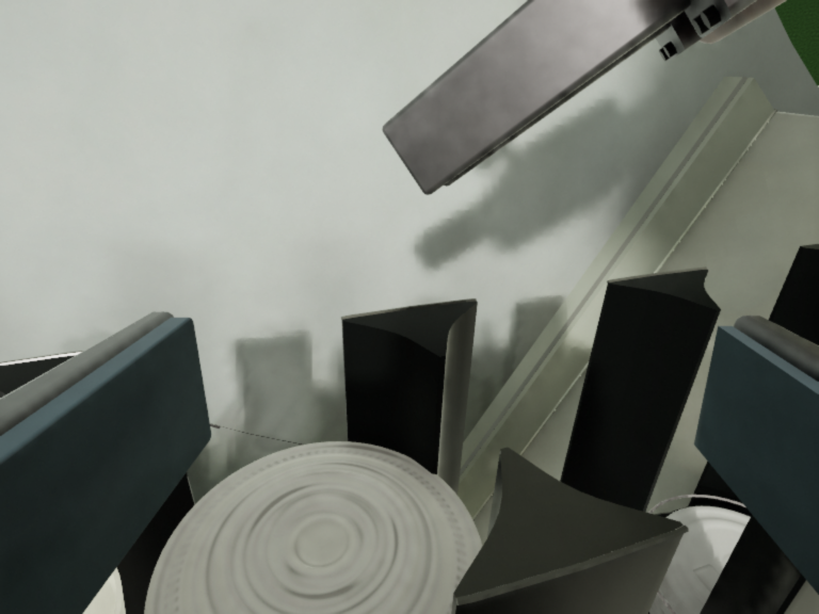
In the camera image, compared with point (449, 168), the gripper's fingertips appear lower.
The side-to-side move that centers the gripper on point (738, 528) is 17 centimetres right.
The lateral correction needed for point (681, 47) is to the right.
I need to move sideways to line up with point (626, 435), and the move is 9 centimetres right.
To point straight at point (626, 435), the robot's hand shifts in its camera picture down.
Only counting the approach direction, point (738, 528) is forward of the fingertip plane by 16 centimetres.
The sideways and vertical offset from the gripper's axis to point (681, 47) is 6 centimetres right and 6 centimetres up.
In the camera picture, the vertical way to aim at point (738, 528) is down.
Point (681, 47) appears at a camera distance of 13 centimetres.
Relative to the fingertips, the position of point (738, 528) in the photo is lower.
